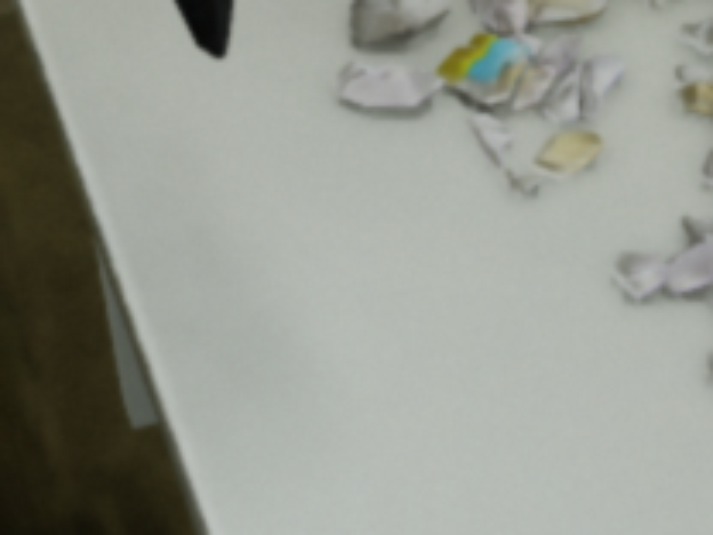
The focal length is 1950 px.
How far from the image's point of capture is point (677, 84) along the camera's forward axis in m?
0.913

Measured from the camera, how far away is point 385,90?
915 mm

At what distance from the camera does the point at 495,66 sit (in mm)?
918

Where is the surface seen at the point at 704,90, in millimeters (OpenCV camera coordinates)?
(157, -80, 895)

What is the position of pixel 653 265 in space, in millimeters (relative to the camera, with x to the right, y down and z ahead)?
(120, -1, 797)

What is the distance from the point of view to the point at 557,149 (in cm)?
87.2

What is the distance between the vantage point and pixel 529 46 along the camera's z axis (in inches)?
36.81

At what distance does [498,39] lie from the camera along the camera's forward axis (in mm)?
938

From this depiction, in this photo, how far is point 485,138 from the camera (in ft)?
2.913

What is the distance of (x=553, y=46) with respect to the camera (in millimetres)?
939

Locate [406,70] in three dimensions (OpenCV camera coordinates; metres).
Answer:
(0.023, -0.093, 0.929)

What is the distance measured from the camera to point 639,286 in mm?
787
